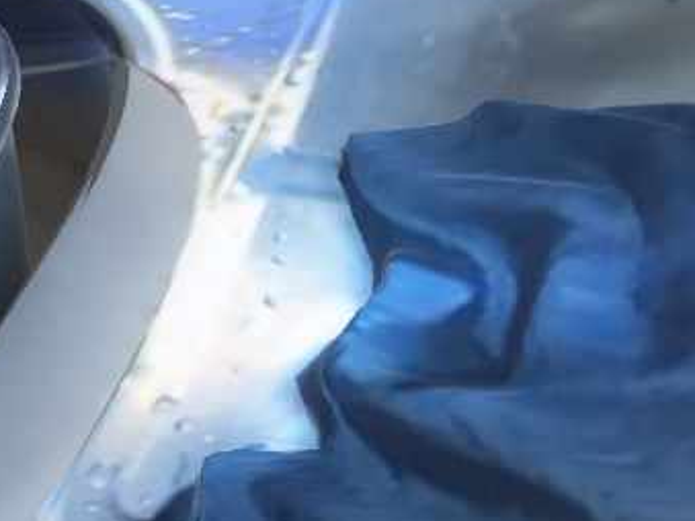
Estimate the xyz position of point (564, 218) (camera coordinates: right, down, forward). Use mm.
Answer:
(51, -9, 213)

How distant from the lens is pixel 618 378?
194 mm

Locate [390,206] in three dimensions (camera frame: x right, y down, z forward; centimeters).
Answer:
(1.1, -1.4, 22.8)

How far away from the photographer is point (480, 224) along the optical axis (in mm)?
222

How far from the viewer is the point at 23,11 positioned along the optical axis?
0.38 metres

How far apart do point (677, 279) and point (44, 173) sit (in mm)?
337

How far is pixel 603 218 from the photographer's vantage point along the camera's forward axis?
218mm

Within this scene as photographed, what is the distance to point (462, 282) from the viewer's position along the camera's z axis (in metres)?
0.22

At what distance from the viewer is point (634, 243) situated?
215 millimetres

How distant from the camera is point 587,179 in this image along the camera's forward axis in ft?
0.76

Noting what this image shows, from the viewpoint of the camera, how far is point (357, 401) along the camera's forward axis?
0.619ft

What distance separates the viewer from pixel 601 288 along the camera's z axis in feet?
0.67

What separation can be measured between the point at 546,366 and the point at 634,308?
0.03 metres

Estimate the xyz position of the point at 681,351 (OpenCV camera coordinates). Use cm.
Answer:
(7.2, 2.1, 19.5)

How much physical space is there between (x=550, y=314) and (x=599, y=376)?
0.02 m
